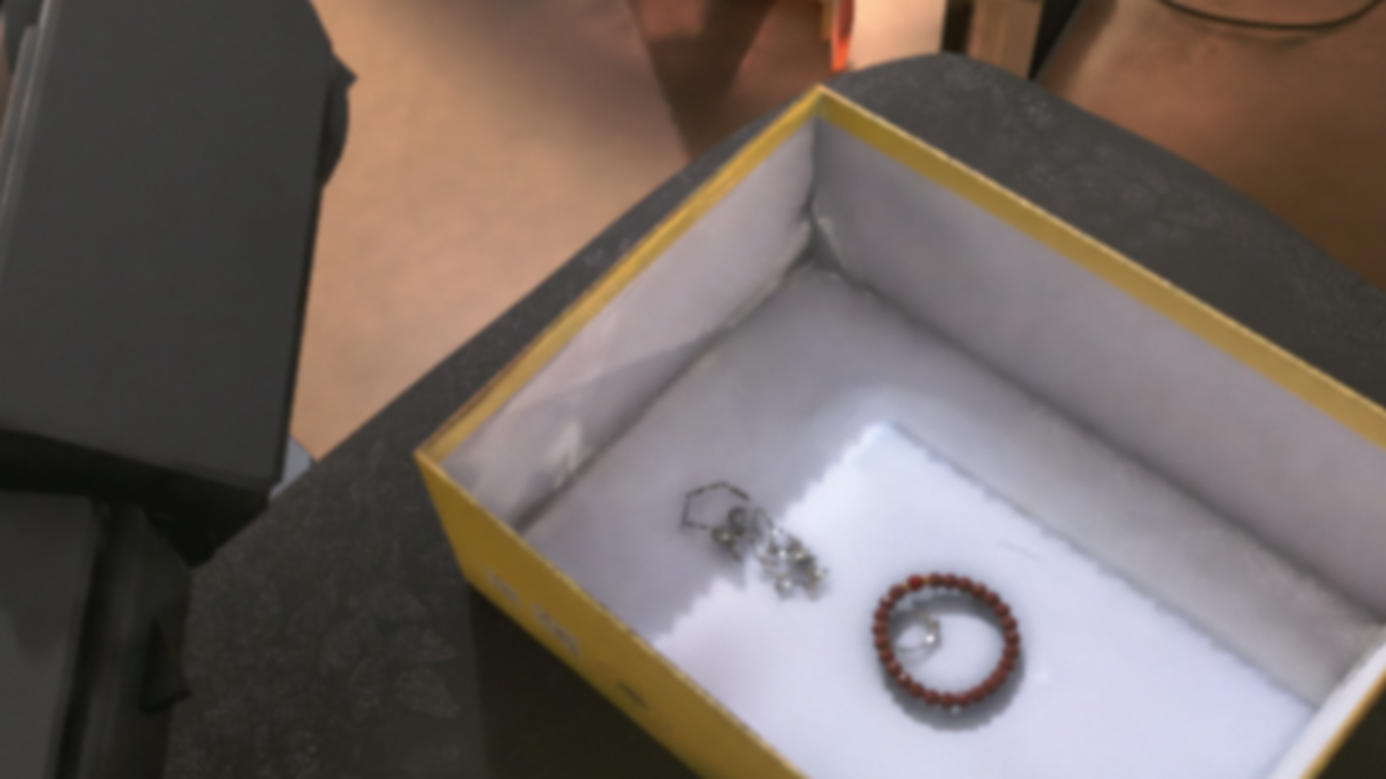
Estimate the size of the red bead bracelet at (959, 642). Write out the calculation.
Actual span ≈ 6.1 cm
Edge pixels: (871, 632), (1019, 650)
Span in the image = √((1019 - 871)² + (650 - 632)²) = 149 px
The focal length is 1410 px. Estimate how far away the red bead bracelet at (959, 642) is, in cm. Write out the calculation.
Distance from the camera = focal length × actual span / span in the image = 1410 × 6.1 / 149 = 57.7 cm
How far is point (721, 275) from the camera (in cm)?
64.9
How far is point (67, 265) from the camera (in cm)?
35.2
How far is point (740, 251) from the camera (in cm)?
64.8
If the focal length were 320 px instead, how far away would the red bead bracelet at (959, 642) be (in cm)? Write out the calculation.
Distance from the camera = focal length × actual span / span in the image = 320 × 6.1 / 149 = 13.1 cm
